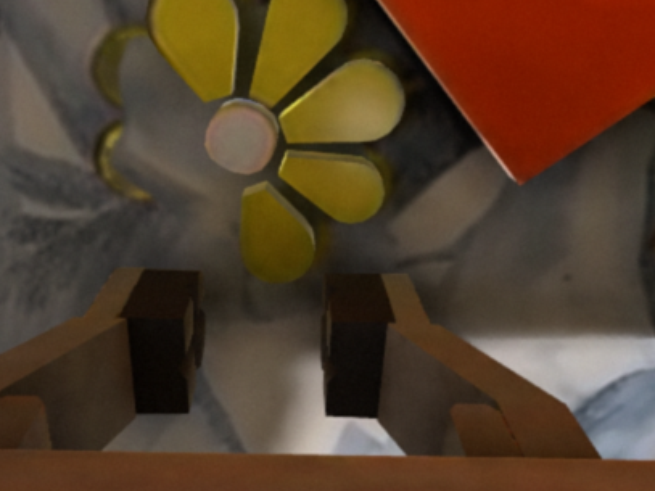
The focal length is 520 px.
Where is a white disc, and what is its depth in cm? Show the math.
Position in the image: (242, 145)
Edges: (210, 120), (273, 151)
Size in the image = √((273 − 210)² + (151 − 120)²) = 70 px
Actual size ≈ 1.1 cm
Depth = focal length × actual size / size in the image = 520 × 1.1 / 70 = 8.2 cm
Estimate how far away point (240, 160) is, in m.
0.086
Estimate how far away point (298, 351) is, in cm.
10.5
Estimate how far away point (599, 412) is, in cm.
10.8
